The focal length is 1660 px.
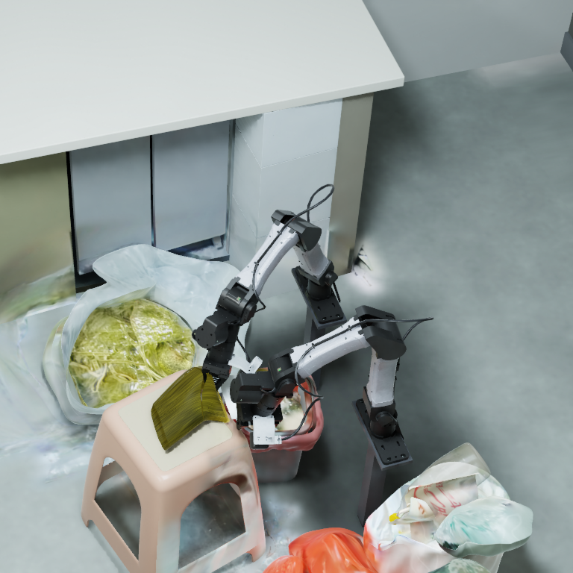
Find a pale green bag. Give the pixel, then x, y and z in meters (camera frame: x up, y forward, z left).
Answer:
[476,536], at (-0.597, 3.950, -0.453)

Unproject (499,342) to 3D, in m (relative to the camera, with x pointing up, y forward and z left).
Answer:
(-0.164, 4.824, -0.620)

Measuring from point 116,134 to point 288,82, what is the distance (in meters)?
0.482

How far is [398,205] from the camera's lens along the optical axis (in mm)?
5160

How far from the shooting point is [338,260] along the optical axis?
489.4 cm

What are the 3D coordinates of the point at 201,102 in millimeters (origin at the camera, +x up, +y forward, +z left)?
(473, 4259, 220)

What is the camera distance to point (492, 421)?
4.636 meters

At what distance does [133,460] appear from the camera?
3.933 metres

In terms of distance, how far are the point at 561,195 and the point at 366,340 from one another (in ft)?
5.606

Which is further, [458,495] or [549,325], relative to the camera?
[549,325]

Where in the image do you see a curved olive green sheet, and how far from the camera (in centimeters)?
[184, 392], 396.3 centimeters

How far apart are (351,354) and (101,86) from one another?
109.1 centimetres

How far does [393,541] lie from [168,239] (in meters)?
1.233

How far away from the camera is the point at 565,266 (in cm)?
503.2

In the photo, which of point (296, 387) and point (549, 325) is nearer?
point (296, 387)

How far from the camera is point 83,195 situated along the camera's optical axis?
4514 mm

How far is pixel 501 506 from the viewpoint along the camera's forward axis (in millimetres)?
4022

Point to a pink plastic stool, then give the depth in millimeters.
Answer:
(219, 445), 3949 millimeters

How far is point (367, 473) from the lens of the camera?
4225mm

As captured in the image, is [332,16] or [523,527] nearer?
[523,527]
